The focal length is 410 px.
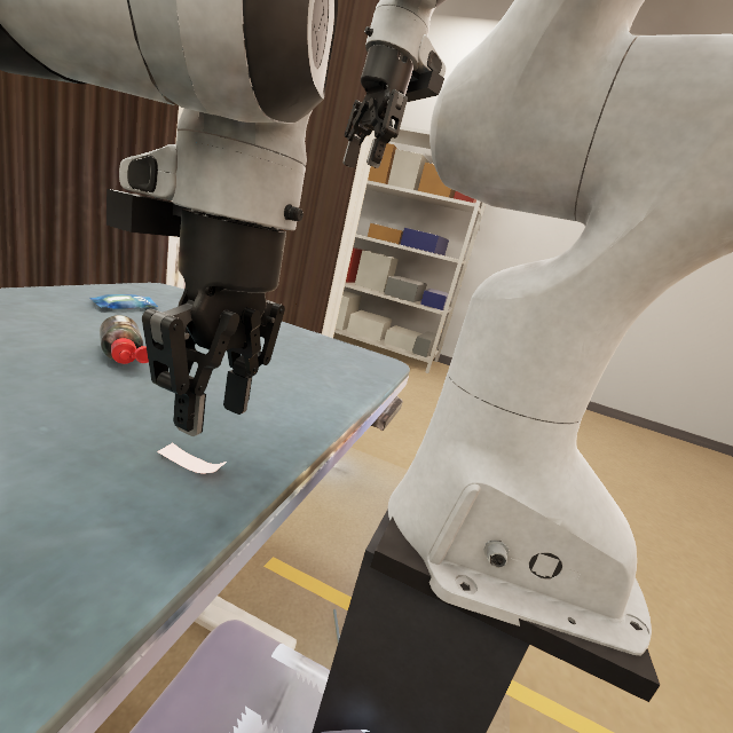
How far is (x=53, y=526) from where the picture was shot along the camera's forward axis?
0.941ft

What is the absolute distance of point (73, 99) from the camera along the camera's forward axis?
0.975 meters

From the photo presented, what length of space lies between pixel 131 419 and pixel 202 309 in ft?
0.731

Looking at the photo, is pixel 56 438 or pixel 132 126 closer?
pixel 56 438

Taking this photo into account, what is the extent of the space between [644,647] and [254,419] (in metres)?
0.416

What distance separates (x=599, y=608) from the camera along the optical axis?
301 millimetres

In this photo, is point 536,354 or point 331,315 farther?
point 331,315

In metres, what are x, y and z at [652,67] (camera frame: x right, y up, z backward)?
(0.158, 0.165, -0.224)

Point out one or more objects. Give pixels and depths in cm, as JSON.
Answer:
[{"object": "white strip", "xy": [190, 462], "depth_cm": 38.8}, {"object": "blue packet", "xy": [123, 304], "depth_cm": 76.4}, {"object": "dark bottle", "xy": [124, 346], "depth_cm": 52.4}]

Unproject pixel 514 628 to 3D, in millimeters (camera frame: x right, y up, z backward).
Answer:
(107, -188, -291)

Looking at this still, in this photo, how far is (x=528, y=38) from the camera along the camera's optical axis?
0.237m

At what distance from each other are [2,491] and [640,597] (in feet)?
1.671

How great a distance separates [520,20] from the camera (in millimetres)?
241

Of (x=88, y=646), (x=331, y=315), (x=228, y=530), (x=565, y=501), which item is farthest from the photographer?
(x=331, y=315)

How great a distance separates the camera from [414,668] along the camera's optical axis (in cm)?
34.9

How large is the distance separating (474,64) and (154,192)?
0.778ft

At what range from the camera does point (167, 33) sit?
16.5 cm

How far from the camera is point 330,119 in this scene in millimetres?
1210
